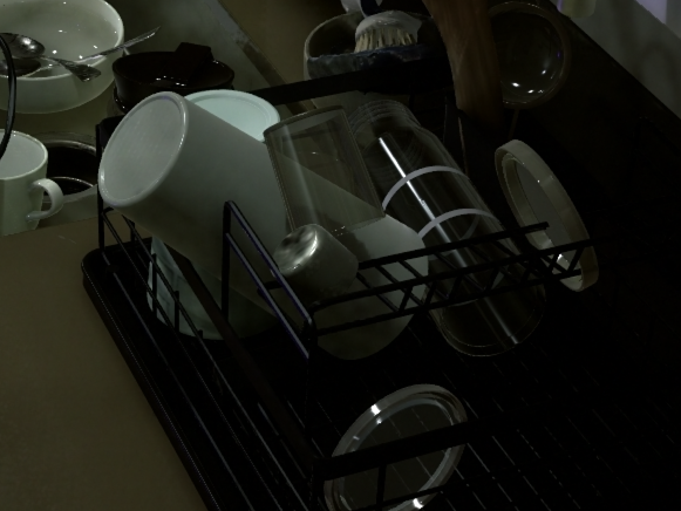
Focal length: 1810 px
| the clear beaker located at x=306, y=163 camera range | 91.3cm. |
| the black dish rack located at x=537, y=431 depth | 108.5cm. |
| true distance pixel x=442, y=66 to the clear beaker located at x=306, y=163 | 33.1cm. |
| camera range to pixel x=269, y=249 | 98.7cm. |
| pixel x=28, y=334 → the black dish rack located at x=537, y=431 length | 32.4cm. |
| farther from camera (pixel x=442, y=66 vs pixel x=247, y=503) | Pixel x=442, y=66. |
